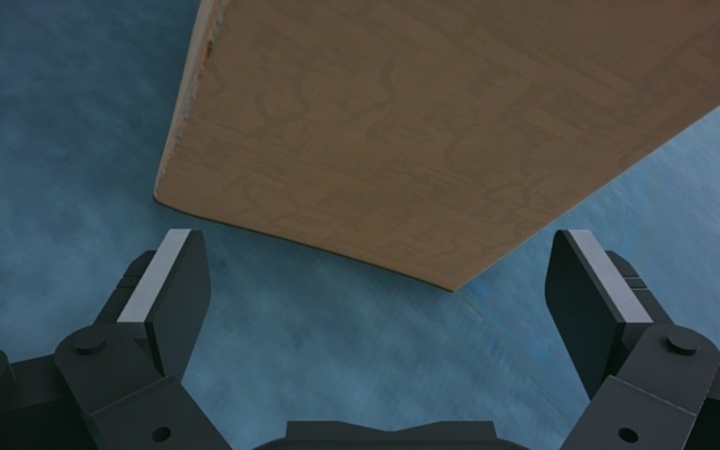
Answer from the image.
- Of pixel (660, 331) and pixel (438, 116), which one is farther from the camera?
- pixel (438, 116)
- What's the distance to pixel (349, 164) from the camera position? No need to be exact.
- 7in
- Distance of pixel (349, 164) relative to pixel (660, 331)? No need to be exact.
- 4in
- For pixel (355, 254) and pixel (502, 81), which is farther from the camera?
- pixel (355, 254)
